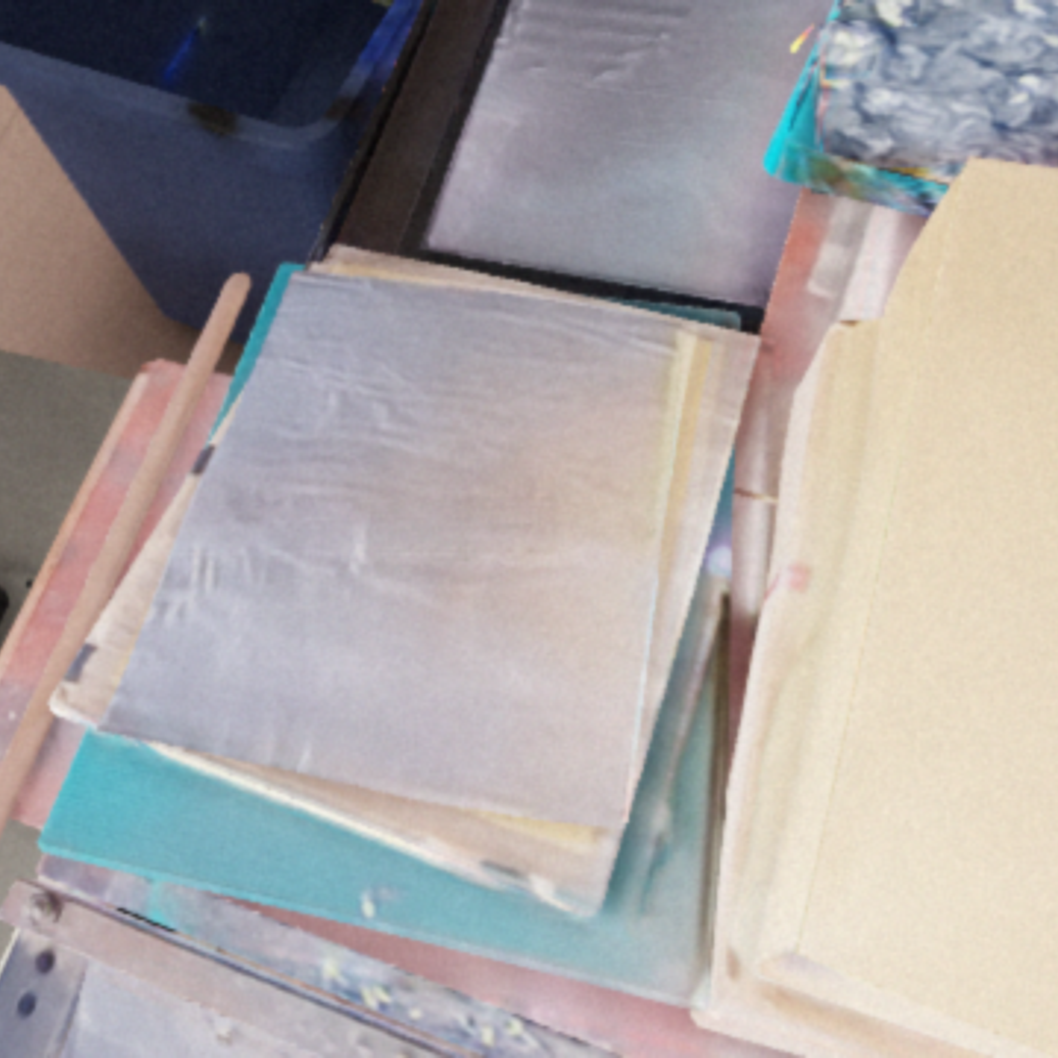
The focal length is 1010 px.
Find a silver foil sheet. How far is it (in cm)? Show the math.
Position in the image: (357, 601)
Edges: (191, 501), (655, 578)
Size in the image = sqrt((655 - 191)^2 + (578 - 501)^2) = 470 px
Actual size ≈ 19.8 cm
Distance from the camera = focal length * actual size / size in the image = 1010 * 19.8 / 470 = 42.5 cm
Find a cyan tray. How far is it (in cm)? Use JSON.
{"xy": [794, 157], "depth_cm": 48.2}
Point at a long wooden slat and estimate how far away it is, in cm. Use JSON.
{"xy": [13, 762], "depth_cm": 45.0}
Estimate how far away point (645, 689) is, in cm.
38.0
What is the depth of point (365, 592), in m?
0.41
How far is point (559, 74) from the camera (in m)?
0.59
